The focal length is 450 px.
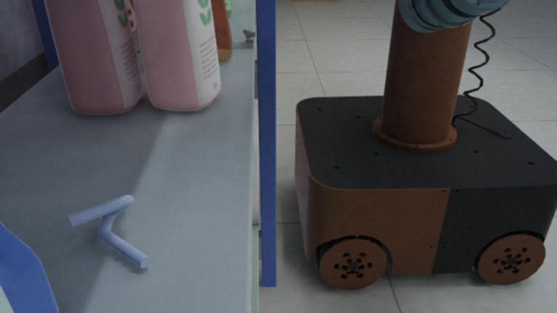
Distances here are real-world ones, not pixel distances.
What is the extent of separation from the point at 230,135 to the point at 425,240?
0.602 meters

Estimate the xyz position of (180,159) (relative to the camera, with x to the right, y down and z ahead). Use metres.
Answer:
(-0.092, 0.002, 0.423)

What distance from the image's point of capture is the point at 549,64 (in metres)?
2.360

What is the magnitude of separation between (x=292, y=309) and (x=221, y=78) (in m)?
0.546

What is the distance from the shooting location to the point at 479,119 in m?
1.126

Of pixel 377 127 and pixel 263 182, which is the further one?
pixel 377 127

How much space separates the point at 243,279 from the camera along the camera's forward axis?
28.6 centimetres

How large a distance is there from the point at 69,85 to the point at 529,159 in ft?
2.915

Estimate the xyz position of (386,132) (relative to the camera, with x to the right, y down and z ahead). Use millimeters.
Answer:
(245, -55, 1023)

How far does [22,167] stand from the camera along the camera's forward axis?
0.419 m

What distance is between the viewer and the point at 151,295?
0.277 m

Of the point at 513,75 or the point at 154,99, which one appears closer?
the point at 154,99

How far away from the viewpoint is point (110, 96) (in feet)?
1.646

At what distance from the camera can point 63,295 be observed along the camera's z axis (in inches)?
10.96

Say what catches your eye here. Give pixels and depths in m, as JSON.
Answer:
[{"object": "blue post", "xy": [270, 266], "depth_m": 0.961}]

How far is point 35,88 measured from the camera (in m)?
0.606

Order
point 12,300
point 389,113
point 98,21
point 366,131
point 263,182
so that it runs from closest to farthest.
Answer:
1. point 12,300
2. point 98,21
3. point 263,182
4. point 389,113
5. point 366,131

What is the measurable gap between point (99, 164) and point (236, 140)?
13.0cm
